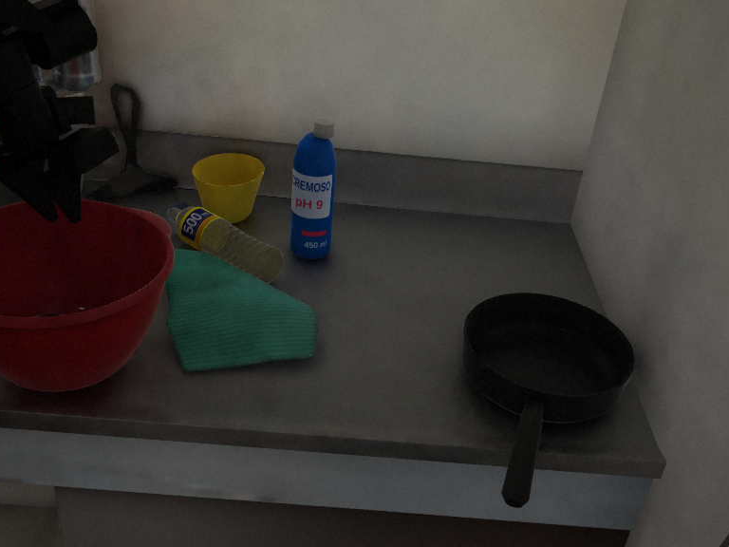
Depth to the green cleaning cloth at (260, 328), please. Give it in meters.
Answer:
1.13 m
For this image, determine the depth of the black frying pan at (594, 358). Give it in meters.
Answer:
1.19 m
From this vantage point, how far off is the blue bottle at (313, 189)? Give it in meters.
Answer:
1.27 m
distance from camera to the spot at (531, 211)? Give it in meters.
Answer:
1.51 m
